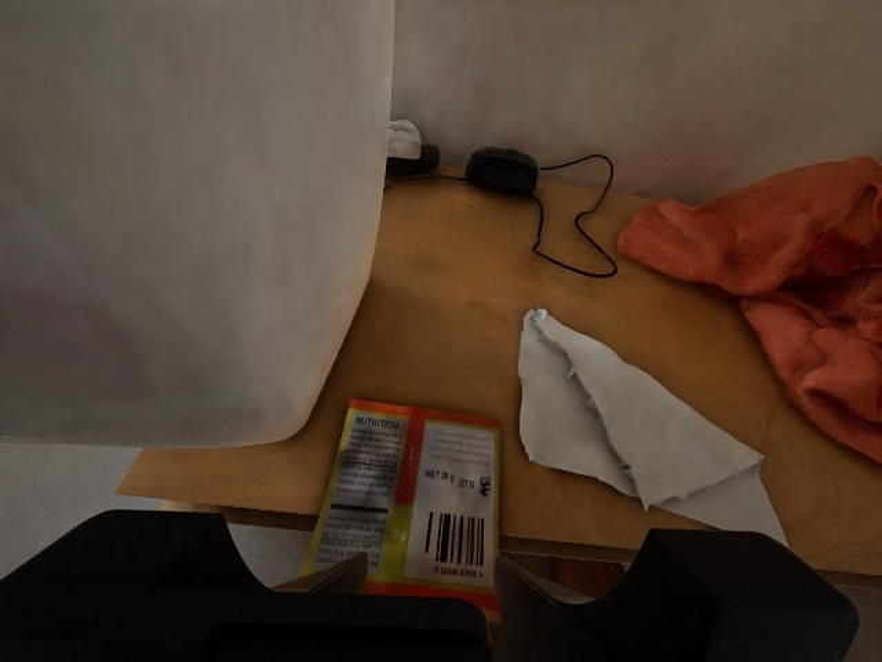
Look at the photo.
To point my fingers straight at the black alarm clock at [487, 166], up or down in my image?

Direction: up.

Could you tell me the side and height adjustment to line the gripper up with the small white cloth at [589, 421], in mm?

Adjust 132 mm to the right and 2 mm up.

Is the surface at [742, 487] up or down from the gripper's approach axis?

To aim directly at the surface at [742, 487], the end effector must shift, in its own frame, down.

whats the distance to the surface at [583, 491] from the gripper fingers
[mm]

Estimated at 144 mm.

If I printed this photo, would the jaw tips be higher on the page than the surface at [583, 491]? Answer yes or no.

No.

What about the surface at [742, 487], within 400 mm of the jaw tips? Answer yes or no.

Yes

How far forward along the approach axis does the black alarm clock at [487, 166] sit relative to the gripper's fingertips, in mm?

337 mm forward.

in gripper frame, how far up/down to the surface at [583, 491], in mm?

The gripper's vertical error to the surface at [583, 491], expressed in its own frame, is 35 mm down.

